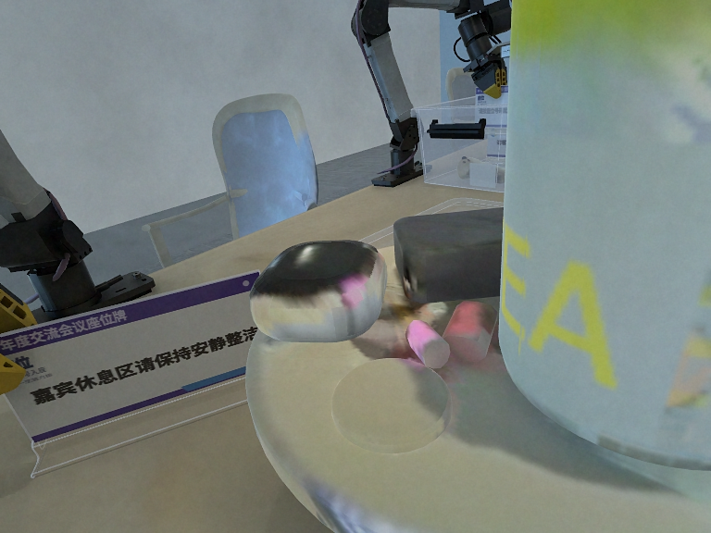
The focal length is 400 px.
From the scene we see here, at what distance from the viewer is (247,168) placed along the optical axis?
4.935 ft

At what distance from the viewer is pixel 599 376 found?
3.63 inches

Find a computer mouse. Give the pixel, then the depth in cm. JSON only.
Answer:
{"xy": [304, 293], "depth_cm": 14.4}

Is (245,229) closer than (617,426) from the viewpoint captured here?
No

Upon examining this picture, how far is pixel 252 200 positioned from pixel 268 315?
1.470m

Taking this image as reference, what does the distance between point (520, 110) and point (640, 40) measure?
0.029 m

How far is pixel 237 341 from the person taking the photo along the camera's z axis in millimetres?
353

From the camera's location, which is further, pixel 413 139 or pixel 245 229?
pixel 245 229

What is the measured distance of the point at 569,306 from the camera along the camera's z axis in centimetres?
9.2

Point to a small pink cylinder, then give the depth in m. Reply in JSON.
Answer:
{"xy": [422, 335], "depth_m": 0.138}

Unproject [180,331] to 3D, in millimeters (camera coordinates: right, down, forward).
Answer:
(-145, 54, 331)

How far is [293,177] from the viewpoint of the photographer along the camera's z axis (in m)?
1.405

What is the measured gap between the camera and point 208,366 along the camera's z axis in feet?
1.153

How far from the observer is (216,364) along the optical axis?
1.159 feet

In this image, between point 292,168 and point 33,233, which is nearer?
point 33,233

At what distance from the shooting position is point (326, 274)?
15.1 cm

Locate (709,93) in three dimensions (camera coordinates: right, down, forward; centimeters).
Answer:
(5.5, -2.7, 6.2)

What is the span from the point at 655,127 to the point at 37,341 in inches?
14.63

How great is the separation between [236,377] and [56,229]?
0.999 ft
